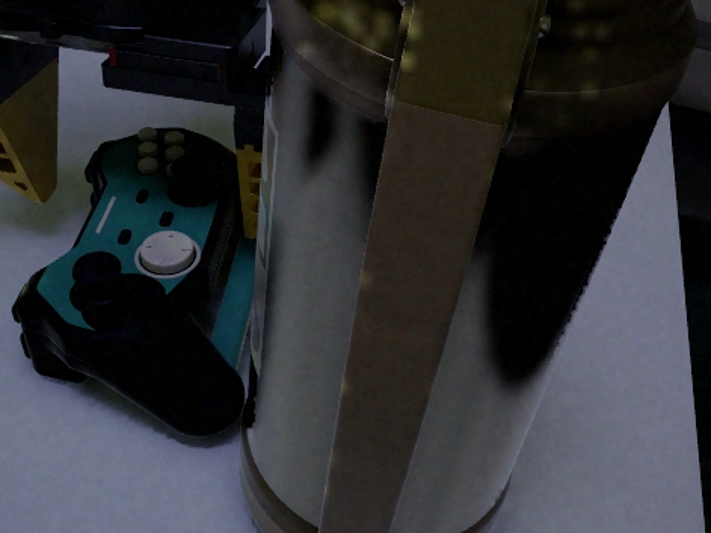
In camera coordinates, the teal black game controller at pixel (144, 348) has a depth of 33 centimeters.
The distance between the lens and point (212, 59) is 32 centimeters.
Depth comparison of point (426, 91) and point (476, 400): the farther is point (476, 400).
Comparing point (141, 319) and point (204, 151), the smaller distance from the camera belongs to point (141, 319).
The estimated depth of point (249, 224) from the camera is 38 centimeters.
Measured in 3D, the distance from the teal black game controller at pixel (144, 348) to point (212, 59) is 11 centimeters.
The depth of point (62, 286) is 35 centimeters.
